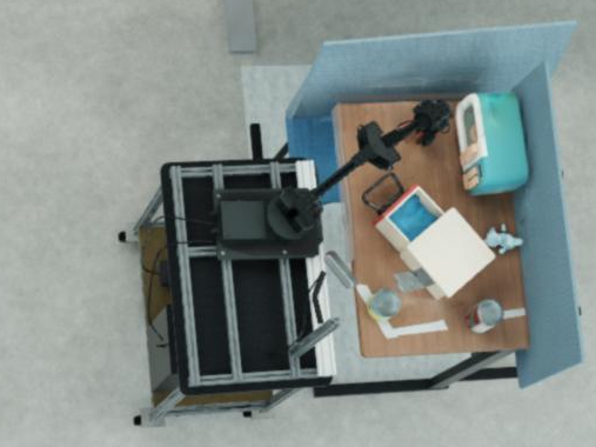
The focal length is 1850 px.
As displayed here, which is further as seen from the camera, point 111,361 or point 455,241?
point 111,361

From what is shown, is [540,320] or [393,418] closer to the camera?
[540,320]

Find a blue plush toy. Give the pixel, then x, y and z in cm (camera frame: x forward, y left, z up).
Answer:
(507, 242), at (422.2, -47.8, -4.4)

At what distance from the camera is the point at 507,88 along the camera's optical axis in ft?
14.57

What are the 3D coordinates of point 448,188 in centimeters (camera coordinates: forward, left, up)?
(425.4, -34.6, 8.0)

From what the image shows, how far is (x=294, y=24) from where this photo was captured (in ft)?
16.35

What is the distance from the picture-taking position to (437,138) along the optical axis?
4.28 meters

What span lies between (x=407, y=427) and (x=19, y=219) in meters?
1.13

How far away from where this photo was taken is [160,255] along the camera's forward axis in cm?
457.2

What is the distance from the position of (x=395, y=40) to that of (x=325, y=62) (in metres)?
0.17

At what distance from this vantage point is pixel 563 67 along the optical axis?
513.8cm

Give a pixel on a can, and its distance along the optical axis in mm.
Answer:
(382,301), 4097 mm

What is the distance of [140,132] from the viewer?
480.9 centimetres

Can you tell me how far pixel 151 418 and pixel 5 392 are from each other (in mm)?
369

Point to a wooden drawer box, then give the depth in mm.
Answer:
(441, 241), 4110 mm

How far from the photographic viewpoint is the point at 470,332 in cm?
418.3

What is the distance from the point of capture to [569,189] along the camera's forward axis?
505.4cm

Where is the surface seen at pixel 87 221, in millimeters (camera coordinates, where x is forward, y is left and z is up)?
(4720, 536, 5)

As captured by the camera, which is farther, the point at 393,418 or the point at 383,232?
the point at 393,418

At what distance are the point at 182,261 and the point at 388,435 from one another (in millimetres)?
976
